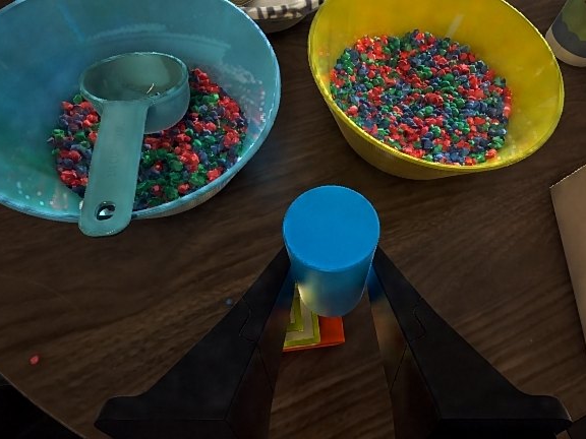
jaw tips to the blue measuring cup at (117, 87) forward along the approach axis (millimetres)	140
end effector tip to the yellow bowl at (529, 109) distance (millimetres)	199
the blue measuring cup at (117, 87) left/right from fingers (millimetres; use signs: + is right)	-148
